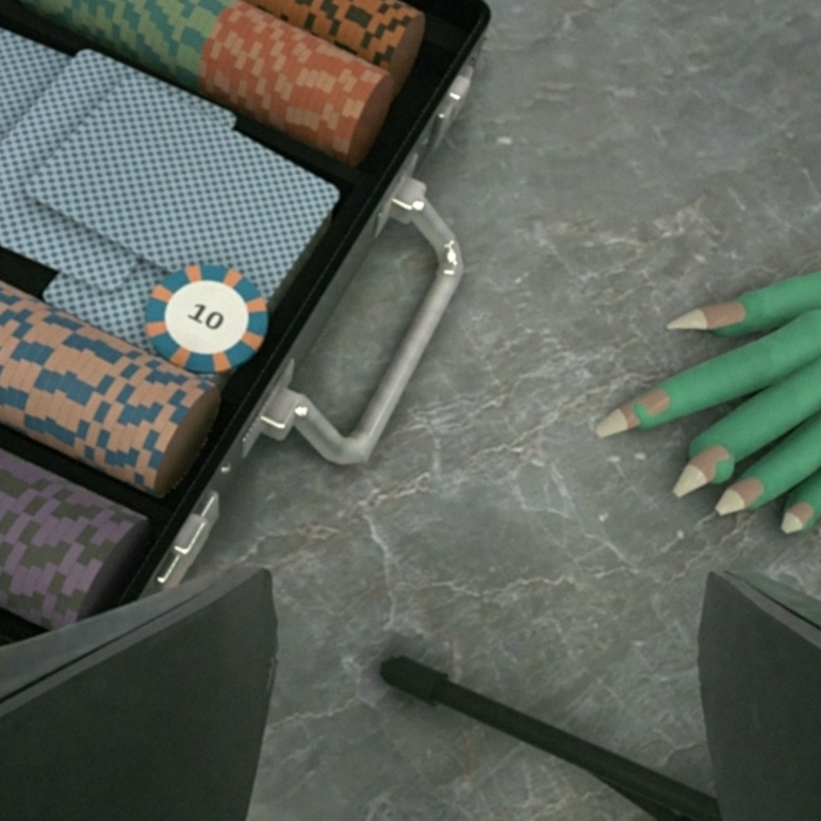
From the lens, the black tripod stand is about 263 millimetres away.
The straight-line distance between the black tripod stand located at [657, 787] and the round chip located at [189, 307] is 208 millimetres.
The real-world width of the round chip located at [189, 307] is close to 39 millimetres.
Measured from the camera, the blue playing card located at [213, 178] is 342 millimetres away.
